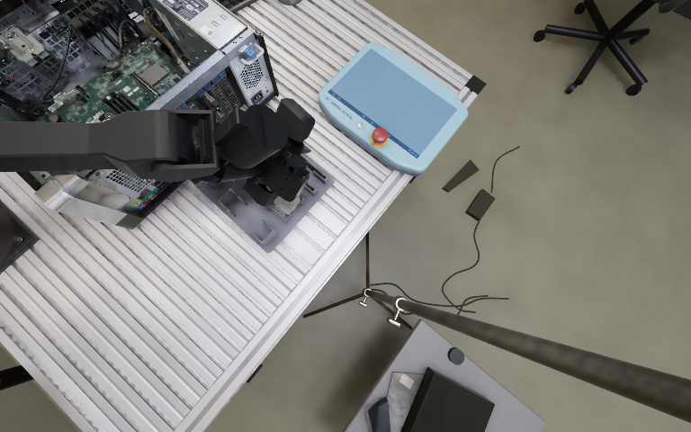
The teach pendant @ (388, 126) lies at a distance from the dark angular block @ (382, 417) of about 75.1 centimeters.
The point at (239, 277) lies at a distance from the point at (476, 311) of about 106.6 centimeters.
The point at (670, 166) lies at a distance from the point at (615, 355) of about 104.7 centimeters.
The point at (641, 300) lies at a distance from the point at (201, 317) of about 180.5 centimeters.
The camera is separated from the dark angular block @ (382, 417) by 71.4 centimeters.
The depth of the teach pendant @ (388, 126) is 58.0 centimeters.
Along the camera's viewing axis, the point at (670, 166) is 139.5 centimeters out.
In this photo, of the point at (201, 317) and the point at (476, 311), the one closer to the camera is the point at (201, 317).
